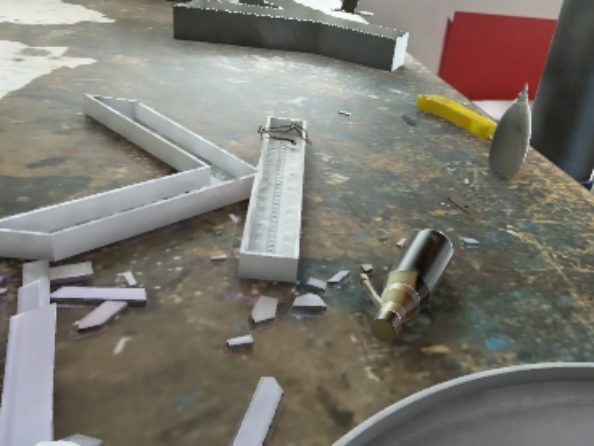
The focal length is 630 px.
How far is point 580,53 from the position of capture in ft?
3.695

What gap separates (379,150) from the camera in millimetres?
739

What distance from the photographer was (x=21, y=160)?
2.043 feet

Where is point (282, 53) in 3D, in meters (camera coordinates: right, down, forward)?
(-0.021, -0.275, 1.069)

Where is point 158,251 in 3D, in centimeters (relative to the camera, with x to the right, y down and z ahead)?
(-10.6, 2.3, 50.3)

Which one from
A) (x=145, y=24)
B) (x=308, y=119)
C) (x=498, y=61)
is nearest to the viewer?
(x=308, y=119)

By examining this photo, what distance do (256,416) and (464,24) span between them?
2108 mm

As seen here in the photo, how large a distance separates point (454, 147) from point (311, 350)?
0.445 m

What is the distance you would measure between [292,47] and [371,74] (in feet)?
0.494

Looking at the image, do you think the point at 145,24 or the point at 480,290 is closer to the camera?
the point at 480,290

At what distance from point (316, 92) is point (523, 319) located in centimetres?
53.2

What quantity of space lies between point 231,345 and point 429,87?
0.703 metres

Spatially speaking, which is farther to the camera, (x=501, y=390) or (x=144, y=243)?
(x=144, y=243)

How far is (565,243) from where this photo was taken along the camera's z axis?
57.9cm

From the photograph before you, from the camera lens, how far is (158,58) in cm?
96.3

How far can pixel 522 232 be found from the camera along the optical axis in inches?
23.26

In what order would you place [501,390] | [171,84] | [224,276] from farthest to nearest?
[171,84] > [224,276] > [501,390]

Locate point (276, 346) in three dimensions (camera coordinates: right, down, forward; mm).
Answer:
(-13, 82, 413)

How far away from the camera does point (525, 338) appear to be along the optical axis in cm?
44.2

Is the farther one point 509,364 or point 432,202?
point 432,202

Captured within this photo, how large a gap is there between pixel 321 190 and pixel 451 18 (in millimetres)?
1766

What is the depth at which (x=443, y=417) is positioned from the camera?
1.181 feet

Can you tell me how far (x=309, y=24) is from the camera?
3.508 ft
